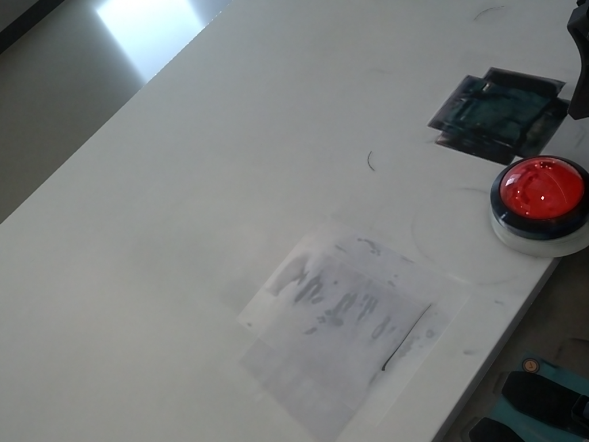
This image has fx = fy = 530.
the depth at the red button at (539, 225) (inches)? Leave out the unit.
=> 21.4
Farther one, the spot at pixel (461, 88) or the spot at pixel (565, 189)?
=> spot at pixel (461, 88)
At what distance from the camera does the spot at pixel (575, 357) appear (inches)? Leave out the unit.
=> 46.6
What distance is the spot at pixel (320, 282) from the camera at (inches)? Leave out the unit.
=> 25.5
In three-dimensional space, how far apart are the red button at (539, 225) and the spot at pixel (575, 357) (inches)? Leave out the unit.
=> 31.5
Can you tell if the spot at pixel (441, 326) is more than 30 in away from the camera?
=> nope
